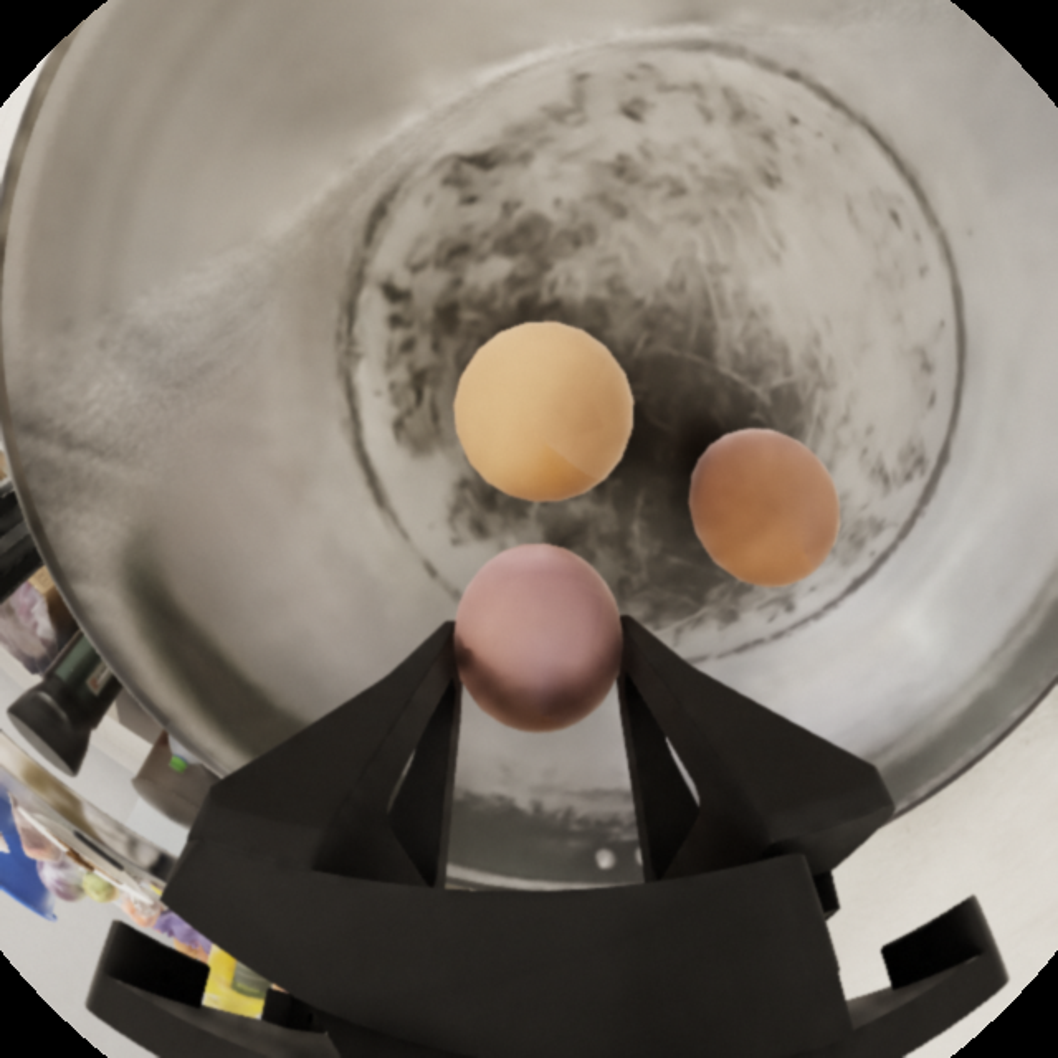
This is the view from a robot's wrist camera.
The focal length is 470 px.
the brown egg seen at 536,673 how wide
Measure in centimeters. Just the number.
3.7
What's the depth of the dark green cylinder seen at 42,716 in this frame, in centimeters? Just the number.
40.6
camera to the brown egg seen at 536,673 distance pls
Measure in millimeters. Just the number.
89
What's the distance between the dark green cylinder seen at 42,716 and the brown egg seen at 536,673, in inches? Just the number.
34.9
